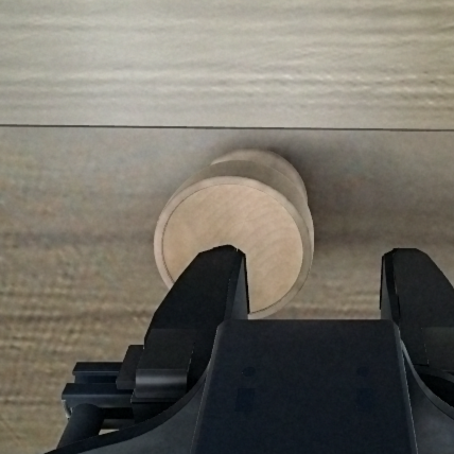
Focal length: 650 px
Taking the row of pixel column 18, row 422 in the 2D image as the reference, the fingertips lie above it.
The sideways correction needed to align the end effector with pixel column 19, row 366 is 125 mm left.
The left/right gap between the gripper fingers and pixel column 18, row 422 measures 129 mm left.
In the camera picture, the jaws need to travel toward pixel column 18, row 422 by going down.
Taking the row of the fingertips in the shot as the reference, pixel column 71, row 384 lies below it.
